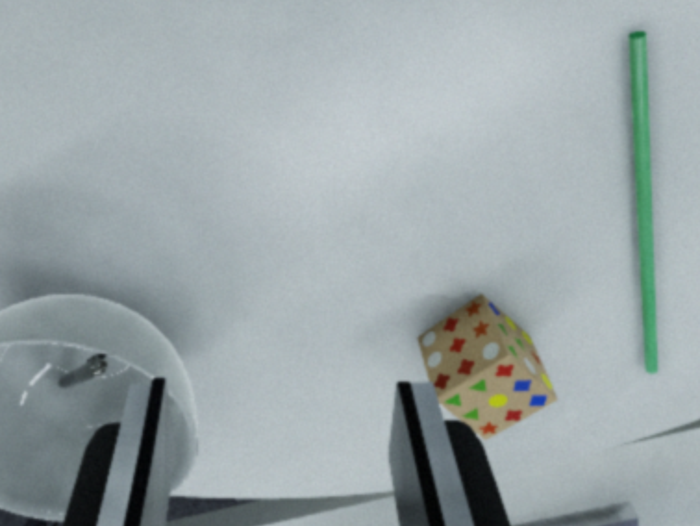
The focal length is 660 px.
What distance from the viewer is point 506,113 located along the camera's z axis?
1.190ft

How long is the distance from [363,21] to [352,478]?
36.7 centimetres

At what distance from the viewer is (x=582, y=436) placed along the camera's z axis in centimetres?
54.2

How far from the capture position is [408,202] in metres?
0.392

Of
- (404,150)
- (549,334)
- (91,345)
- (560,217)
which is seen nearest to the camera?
(91,345)

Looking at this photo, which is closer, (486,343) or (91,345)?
(91,345)

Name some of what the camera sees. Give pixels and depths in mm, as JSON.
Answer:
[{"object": "green stick", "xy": [639, 60], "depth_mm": 344}, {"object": "wooden cube", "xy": [482, 354], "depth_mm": 412}]

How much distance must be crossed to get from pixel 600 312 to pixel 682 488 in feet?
0.755

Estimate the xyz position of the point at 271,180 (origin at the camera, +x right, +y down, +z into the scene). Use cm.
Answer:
(-4.5, -4.8, 37.1)

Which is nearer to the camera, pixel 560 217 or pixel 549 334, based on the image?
pixel 560 217

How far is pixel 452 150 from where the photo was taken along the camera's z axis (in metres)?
0.373

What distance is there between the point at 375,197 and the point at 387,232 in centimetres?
2.7

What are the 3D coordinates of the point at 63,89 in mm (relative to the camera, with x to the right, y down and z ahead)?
(-148, -90, 323)

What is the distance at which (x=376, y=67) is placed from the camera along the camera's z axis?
13.27 inches

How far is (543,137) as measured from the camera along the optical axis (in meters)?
0.375

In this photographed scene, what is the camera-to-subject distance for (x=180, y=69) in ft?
1.063

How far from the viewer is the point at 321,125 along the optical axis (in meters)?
0.353

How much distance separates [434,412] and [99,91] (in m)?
0.273
